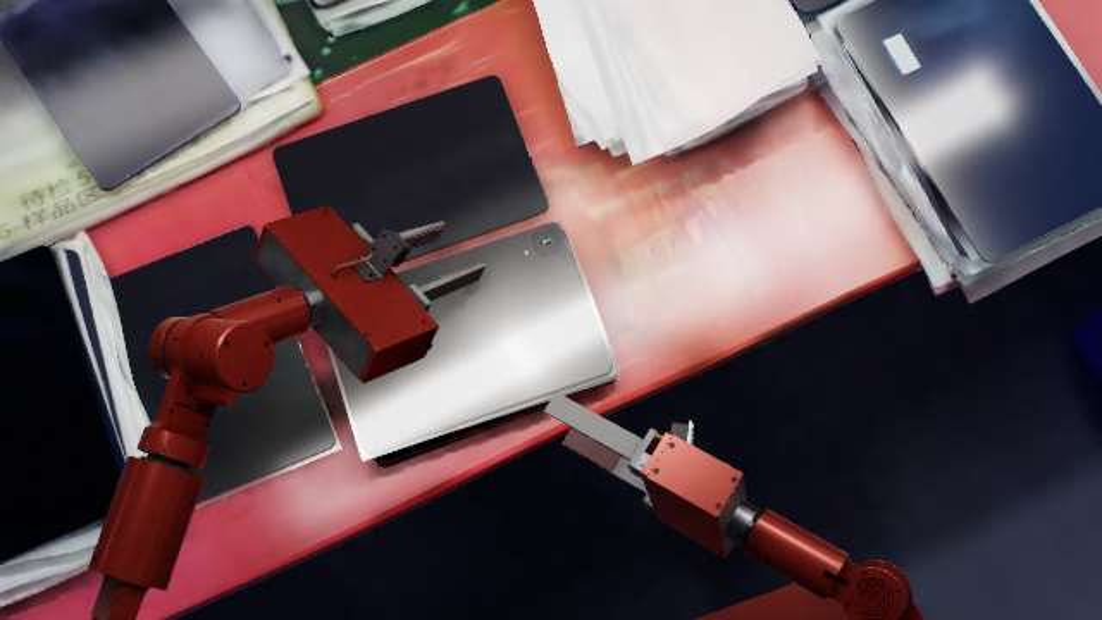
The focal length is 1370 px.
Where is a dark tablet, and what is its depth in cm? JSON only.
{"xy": [111, 55], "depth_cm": 140.0}
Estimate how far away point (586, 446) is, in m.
1.280
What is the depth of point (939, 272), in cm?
134.3
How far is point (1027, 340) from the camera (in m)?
2.111
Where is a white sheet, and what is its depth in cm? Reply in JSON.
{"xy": [563, 57], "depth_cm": 133.8}
